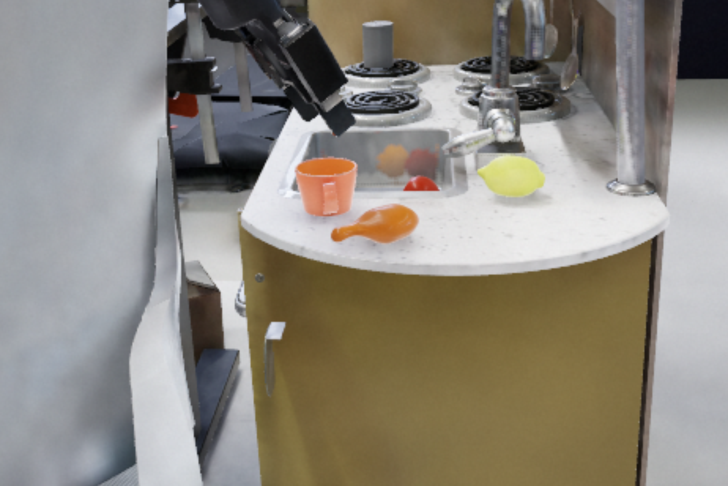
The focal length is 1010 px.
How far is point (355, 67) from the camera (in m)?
1.509
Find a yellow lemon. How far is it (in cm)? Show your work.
Position in the image: (528, 177)
Edges: (479, 176), (544, 176)
Size in pixels = 544 - 479 = 65 px
True size ≈ 6.0 cm
Distance = focal length · true size / size in pixels = 1010 · 6.0 / 65 = 93.2 cm
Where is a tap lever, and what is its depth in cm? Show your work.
Position in the image: (471, 141)
Edges: (441, 148), (515, 123)
Size in pixels = √((515 - 441)² + (148 - 123)²) = 78 px
True size ≈ 7.7 cm
Distance = focal length · true size / size in pixels = 1010 · 7.7 / 78 = 99.7 cm
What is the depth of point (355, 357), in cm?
102.9
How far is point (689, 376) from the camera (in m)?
1.721
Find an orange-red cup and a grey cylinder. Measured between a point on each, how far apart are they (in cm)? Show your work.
Orange-red cup: at (323, 188), depth ≈ 90.6 cm
Grey cylinder: at (374, 35), depth ≈ 143.0 cm
Offset across the image ≈ 24.4 cm
Depth offset = 143.0 - 90.6 = 52.4 cm
Total distance = √(offset across the image² + depth offset²) = √(24.4² + 52.4²) = 57.8 cm
